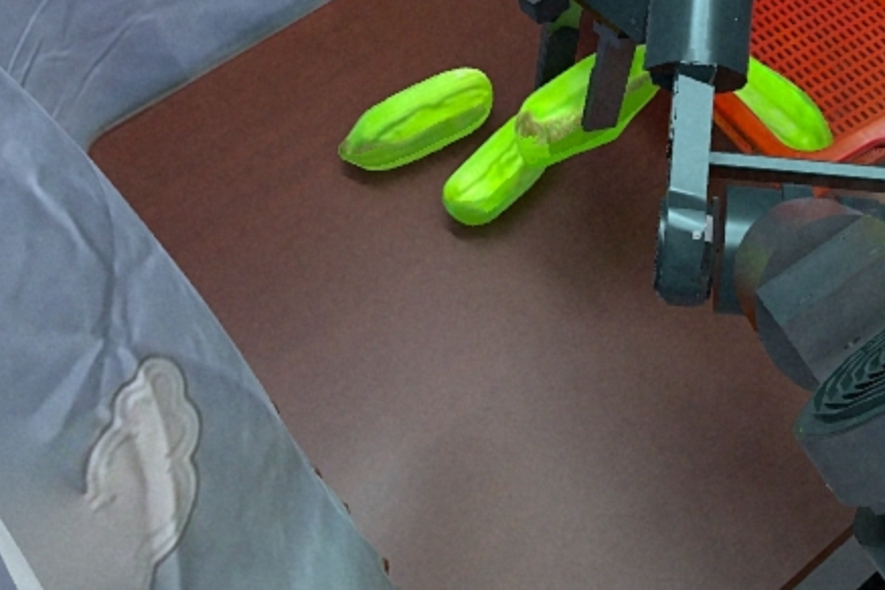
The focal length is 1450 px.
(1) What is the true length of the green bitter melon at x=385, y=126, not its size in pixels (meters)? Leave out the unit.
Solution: 0.12
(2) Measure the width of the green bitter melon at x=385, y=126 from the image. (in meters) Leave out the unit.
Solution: 0.05
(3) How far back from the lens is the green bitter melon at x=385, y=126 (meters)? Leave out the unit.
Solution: 1.04
